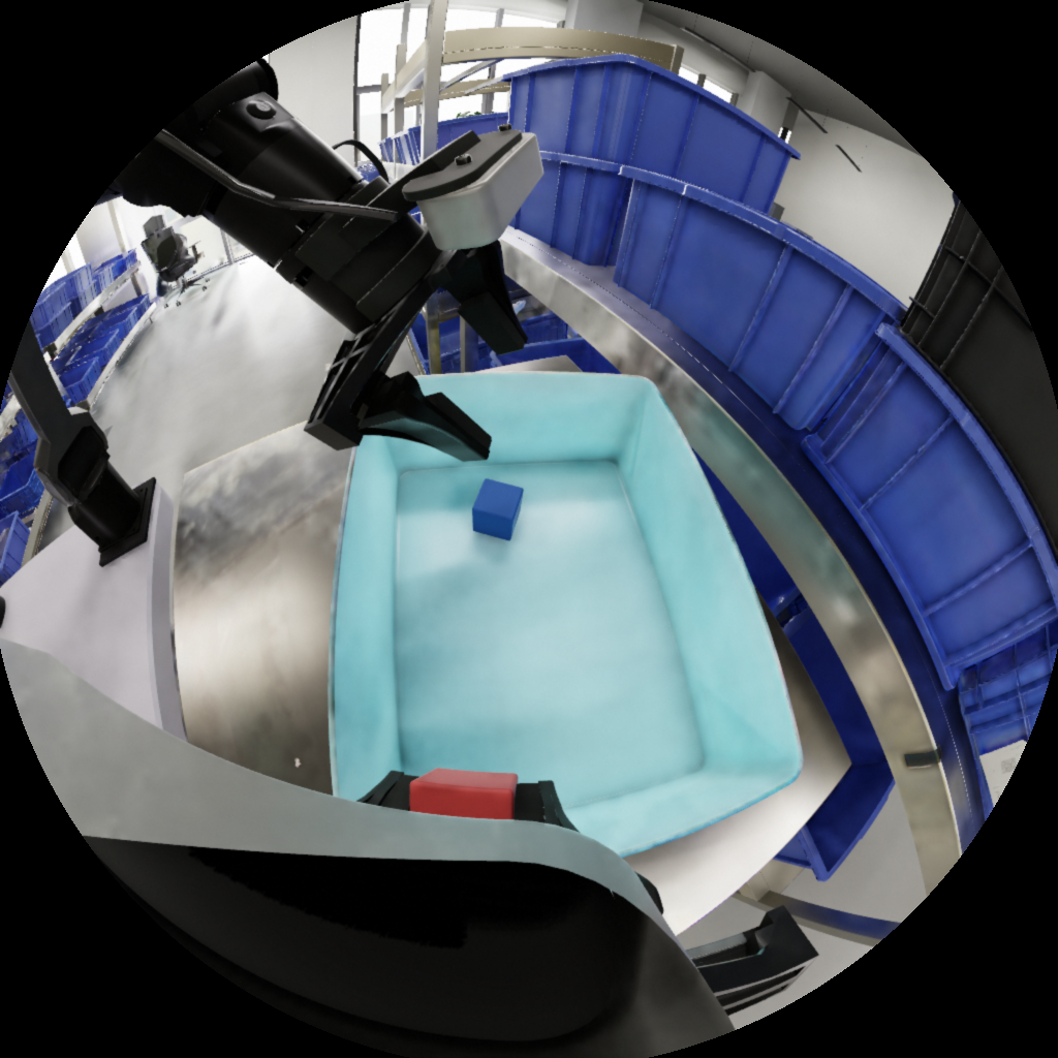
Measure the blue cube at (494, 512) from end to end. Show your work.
Actual span ~ 4.5 cm
Edges: (489, 534), (503, 482)
Span in the image = sqrt((503 - 489)**2 + (534 - 482)**2) = 54 px
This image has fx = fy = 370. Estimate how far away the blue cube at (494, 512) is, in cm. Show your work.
Depth = focal length * actual span / span in the image = 370 * 4.5 / 54 = 30.8 cm
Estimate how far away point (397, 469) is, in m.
0.34
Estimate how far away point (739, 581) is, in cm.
21.0
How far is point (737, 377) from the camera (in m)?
0.34
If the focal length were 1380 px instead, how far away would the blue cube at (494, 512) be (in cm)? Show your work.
Depth = focal length * actual span / span in the image = 1380 * 4.5 / 54 = 115.0 cm
